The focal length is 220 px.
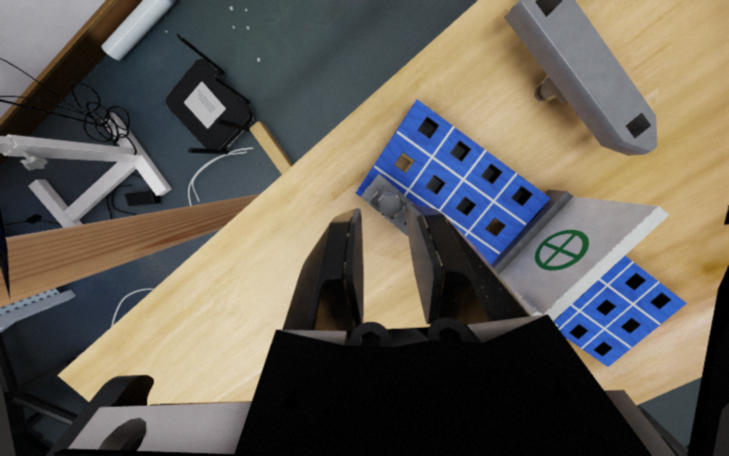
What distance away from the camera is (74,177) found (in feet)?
2.785

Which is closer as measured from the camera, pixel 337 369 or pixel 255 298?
pixel 337 369

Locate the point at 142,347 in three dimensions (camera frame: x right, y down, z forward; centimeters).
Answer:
(-17.9, 9.6, 18.0)

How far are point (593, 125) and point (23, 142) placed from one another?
101.7 cm

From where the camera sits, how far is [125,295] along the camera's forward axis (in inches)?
37.91

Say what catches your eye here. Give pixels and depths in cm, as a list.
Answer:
- power brick (143,199): 82.3 cm
- long gray toy ship (576,41): 9.2 cm
- router (196,92): 72.0 cm
- screen (574,238): 10.6 cm
- patrol boat (377,197): 11.4 cm
- paper roll (119,38): 68.9 cm

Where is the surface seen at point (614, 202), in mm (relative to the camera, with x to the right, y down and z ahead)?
(113, -11, 100)

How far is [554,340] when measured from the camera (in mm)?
25

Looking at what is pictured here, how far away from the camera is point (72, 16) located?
62.7cm

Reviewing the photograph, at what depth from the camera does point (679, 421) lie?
3.161 feet

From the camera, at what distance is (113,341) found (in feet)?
0.592

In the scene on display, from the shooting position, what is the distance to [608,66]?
0.308 ft

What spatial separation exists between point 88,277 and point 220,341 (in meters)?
1.322

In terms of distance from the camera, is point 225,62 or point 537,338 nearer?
point 537,338

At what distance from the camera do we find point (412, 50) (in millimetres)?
694

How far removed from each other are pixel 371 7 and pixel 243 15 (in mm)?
400

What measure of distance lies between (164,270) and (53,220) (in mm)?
470

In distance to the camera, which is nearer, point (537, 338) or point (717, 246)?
point (537, 338)
